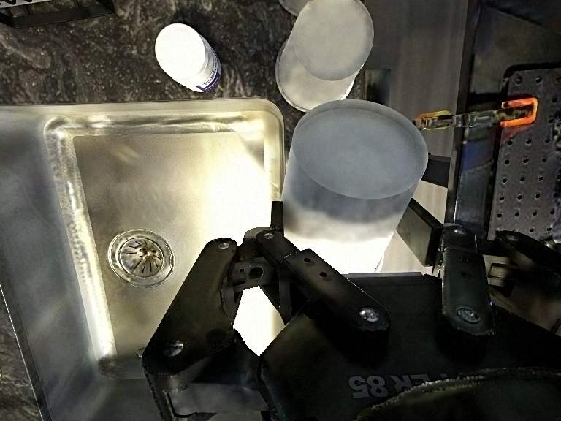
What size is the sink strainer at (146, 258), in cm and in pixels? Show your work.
Real size ~ 8.3 cm
Opposite edges: (119, 258), (163, 258)
Size in the image = 163 - 119 = 44 px
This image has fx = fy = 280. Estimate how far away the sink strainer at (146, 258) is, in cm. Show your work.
Depth = focal length * real size / size in the image = 280 * 8.3 / 44 = 52.8 cm
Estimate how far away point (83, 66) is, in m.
0.306
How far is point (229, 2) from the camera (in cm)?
29.2
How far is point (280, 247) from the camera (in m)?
0.110
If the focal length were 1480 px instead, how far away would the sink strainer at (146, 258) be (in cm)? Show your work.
Depth = focal length * real size / size in the image = 1480 * 8.3 / 44 = 279.2 cm
